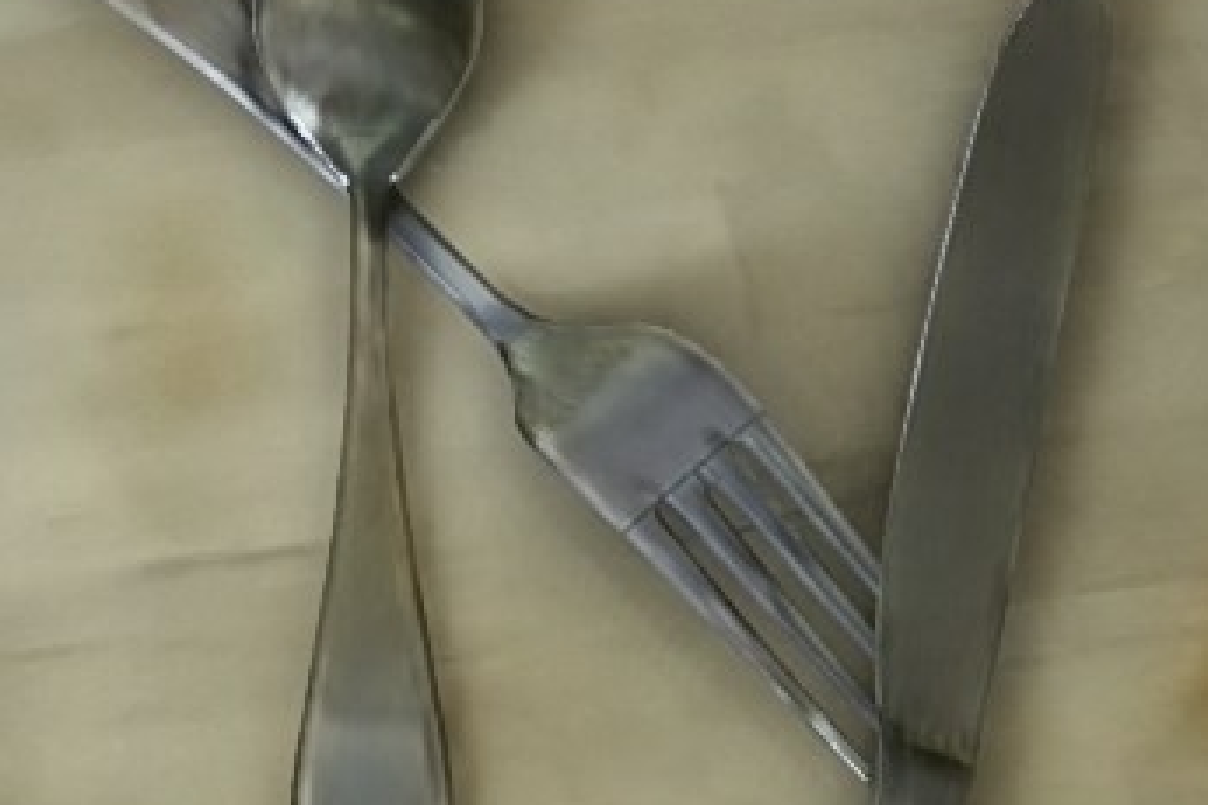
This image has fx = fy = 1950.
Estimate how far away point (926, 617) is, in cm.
26.4
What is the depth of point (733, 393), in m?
0.268
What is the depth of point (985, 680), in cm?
26.2
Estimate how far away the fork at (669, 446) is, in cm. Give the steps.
True size ~ 2.7 cm
Edges: (602, 513), (738, 379)
Size in pixels = sqrt((738 - 602)**2 + (513 - 379)**2) = 191 px
Depth = focal length * true size / size in pixels = 1950 * 2.7 / 191 = 27.6 cm
